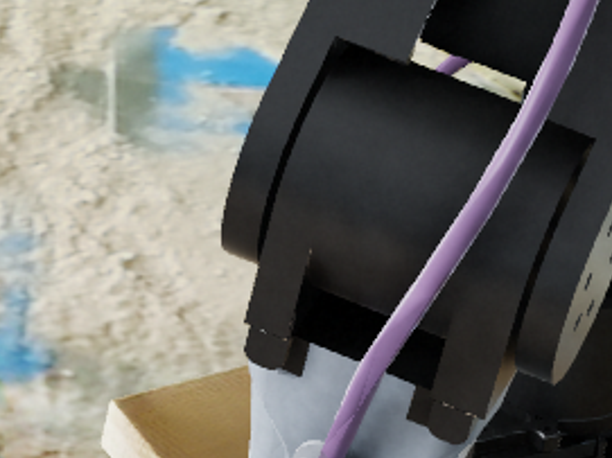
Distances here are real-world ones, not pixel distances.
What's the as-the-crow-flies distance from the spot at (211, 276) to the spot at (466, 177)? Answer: 644 millimeters
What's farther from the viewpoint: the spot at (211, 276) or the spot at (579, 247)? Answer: The spot at (211, 276)
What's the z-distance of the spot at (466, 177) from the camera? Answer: 1025 millimeters
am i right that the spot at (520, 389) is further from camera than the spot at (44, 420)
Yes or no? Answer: No
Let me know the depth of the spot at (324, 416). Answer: 1067 millimeters
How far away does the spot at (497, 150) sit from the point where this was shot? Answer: 1028 millimeters
